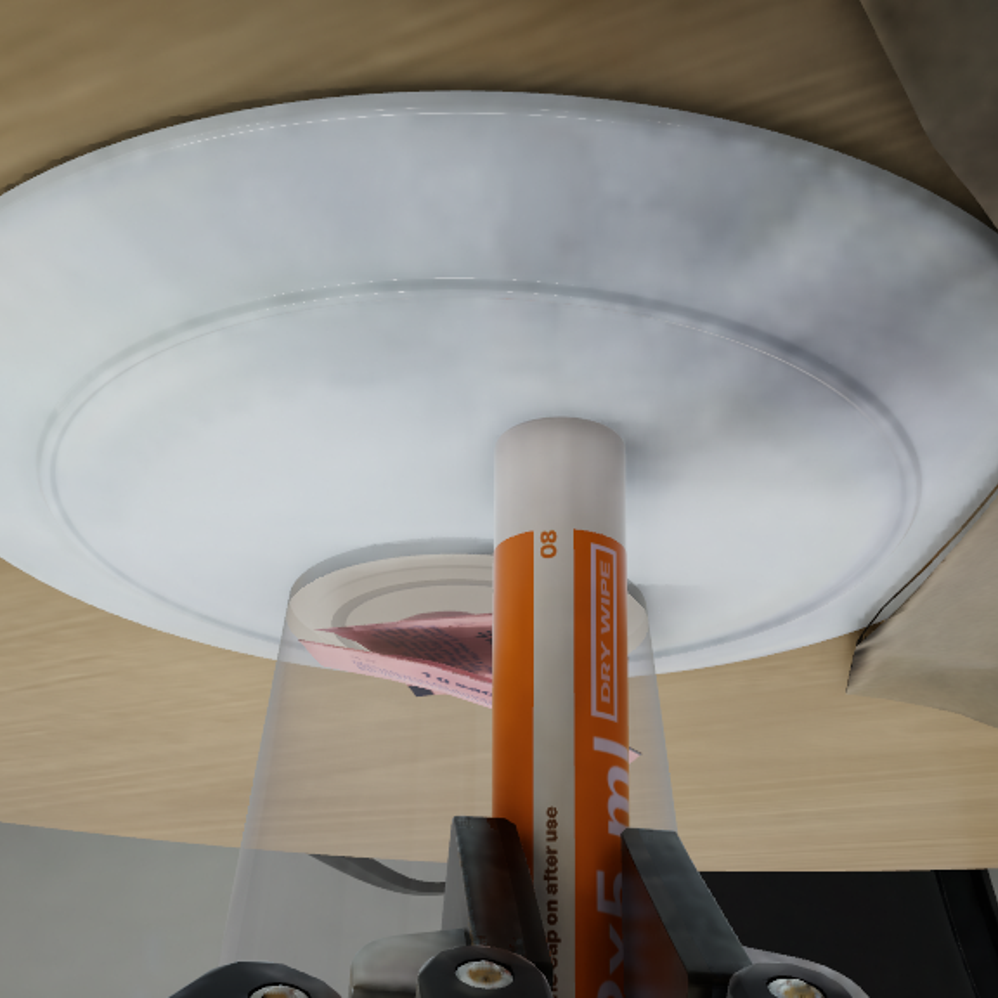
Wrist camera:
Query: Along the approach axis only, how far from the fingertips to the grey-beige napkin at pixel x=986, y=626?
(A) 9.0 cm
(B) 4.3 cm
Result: A
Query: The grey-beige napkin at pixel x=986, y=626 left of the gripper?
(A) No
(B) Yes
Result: A
